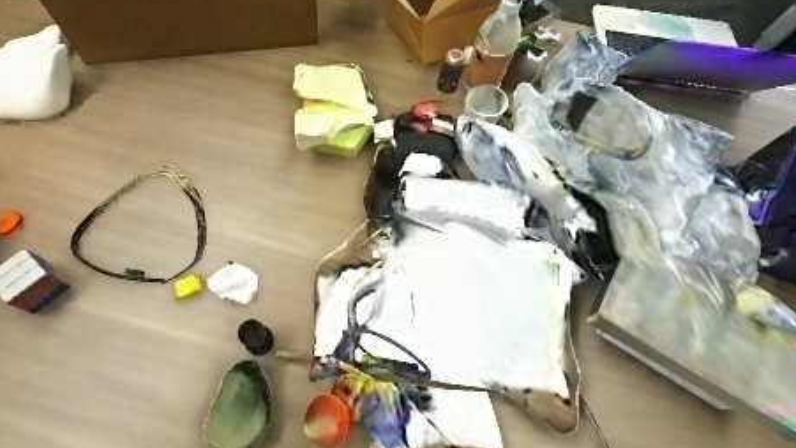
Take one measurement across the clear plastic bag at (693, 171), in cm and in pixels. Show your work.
Actual size ~ 16.9 cm
Opposite edges: (652, 222), (726, 132)
Apparent size = sqrt((726 - 652)**2 + (222 - 132)**2) = 117 px
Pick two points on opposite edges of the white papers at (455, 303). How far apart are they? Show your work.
Actual size ~ 37.4 cm
Opposite edges: (320, 261), (571, 340)
Apparent size = sqrt((571 - 320)**2 + (340 - 261)**2) = 263 px
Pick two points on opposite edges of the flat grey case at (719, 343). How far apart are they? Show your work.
Actual size ~ 13.1 cm
Opposite edges: (692, 392), (739, 308)
Apparent size = sqrt((739 - 692)**2 + (392 - 308)**2) = 96 px
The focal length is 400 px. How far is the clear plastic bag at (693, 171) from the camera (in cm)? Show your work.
Distance = focal length * actual size / apparent size = 400 * 16.9 / 117 = 57.8 cm
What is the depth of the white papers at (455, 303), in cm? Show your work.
Distance = focal length * actual size / apparent size = 400 * 37.4 / 263 = 56.9 cm
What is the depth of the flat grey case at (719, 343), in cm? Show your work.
Distance = focal length * actual size / apparent size = 400 * 13.1 / 96 = 54.6 cm
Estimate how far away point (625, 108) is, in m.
0.545
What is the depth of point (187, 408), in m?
0.530
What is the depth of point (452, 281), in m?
0.590
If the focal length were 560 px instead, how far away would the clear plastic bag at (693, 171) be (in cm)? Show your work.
Distance = focal length * actual size / apparent size = 560 * 16.9 / 117 = 80.9 cm
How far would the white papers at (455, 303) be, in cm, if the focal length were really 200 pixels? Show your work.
Distance = focal length * actual size / apparent size = 200 * 37.4 / 263 = 28.4 cm
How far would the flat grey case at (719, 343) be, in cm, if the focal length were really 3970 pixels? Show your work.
Distance = focal length * actual size / apparent size = 3970 * 13.1 / 96 = 541.7 cm
